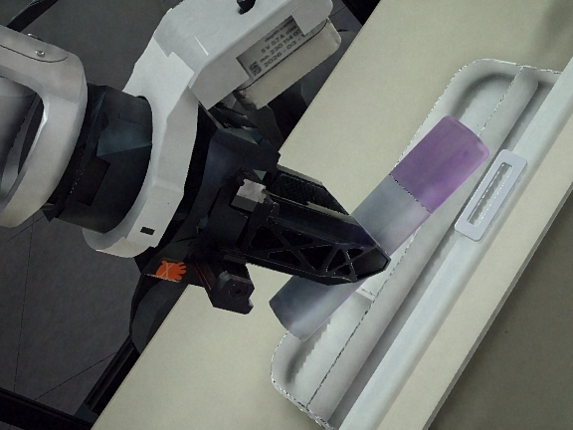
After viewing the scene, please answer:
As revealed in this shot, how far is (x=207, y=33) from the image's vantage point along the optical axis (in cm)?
25.8

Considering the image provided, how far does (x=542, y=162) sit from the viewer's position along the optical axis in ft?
0.850

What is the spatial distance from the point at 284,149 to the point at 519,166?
260 mm

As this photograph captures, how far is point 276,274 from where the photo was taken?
0.450 m

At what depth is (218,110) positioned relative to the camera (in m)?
0.288

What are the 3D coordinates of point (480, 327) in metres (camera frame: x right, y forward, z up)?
(0.080, 0.322, -0.047)

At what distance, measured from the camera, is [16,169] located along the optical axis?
0.283m

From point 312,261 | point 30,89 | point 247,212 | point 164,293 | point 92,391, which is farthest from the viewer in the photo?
point 92,391

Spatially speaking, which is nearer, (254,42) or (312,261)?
(254,42)

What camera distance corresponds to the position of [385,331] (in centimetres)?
38.1

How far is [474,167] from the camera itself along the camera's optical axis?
32.8 centimetres

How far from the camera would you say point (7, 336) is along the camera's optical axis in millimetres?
2101

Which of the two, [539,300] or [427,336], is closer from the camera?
[427,336]

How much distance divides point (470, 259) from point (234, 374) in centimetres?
21.3

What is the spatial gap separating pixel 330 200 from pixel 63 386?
164.8 centimetres

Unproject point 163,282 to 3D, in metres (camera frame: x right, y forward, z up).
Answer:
(-0.098, 0.632, -0.053)

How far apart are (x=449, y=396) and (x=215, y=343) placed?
6.14 inches
